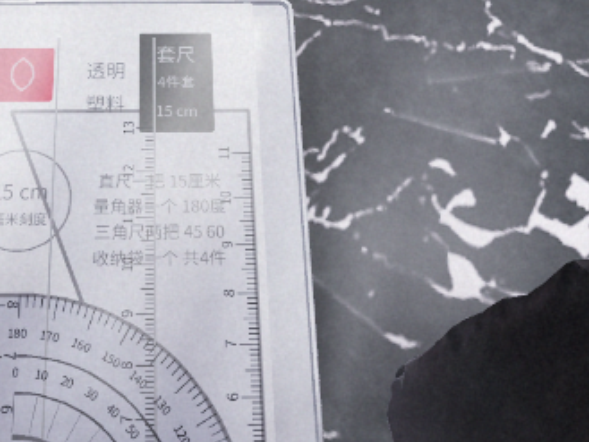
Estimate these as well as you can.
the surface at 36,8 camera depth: 144 mm
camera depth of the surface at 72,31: 145 mm
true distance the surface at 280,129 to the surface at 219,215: 24 mm
